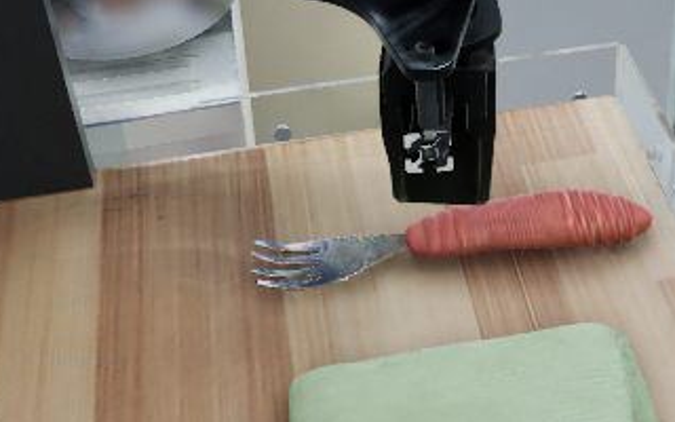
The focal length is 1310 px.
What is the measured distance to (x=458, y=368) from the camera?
388 millimetres

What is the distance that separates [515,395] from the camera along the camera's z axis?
0.38 meters

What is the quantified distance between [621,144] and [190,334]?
0.17 m

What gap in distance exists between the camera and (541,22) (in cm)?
147.1

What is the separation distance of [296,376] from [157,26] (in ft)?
0.51

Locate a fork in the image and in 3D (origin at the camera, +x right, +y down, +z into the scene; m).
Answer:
(338, 260), at (0.000, 0.016, 0.438)

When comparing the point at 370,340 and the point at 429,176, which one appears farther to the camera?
the point at 370,340

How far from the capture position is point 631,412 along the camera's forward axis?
369mm

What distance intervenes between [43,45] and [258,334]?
12.1 centimetres

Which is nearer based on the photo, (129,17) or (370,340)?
(370,340)

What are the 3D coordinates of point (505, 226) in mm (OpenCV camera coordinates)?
(55, 5, 425)

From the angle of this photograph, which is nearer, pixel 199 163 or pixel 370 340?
pixel 370 340

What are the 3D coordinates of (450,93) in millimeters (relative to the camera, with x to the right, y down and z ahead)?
(26, -27, 306)

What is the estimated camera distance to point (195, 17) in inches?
19.56

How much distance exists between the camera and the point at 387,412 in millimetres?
377

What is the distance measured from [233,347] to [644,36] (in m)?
1.11

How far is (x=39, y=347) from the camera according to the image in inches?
16.74

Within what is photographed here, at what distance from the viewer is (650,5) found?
1.48 meters
